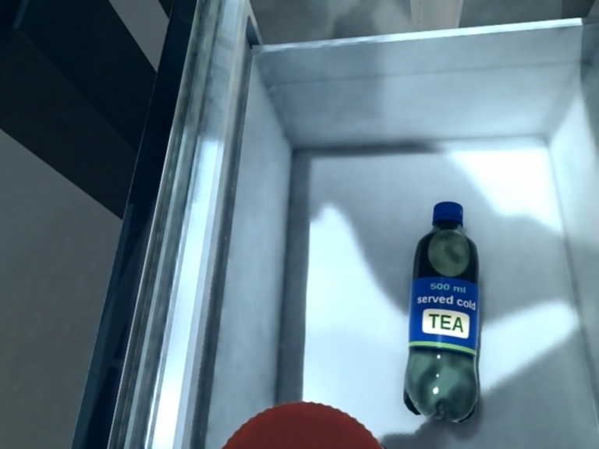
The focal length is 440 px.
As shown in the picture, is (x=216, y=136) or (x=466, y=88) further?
(x=466, y=88)

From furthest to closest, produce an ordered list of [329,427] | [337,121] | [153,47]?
[153,47]
[337,121]
[329,427]

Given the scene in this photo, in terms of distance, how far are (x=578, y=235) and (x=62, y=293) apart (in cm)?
124.2

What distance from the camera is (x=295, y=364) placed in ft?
1.498

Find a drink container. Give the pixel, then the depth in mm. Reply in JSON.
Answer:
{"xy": [452, 329], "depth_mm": 386}

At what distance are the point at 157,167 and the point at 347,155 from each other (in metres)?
0.287

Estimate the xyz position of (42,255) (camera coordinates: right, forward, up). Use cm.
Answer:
(-75.6, 129.1, -9.1)

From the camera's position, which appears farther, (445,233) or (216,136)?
(445,233)

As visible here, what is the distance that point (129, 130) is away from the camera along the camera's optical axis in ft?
1.819

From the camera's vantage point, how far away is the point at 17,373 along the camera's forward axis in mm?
1156

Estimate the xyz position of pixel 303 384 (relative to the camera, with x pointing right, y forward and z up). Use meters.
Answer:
(0.004, 0.447, -0.163)

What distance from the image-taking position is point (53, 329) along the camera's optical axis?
118.9cm

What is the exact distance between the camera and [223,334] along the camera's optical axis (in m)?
0.334

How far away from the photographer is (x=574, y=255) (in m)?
0.443

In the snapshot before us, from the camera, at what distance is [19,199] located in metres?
1.391

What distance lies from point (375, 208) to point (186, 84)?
25.8 cm

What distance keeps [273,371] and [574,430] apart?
28.1 centimetres

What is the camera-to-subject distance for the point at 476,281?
41.2 centimetres
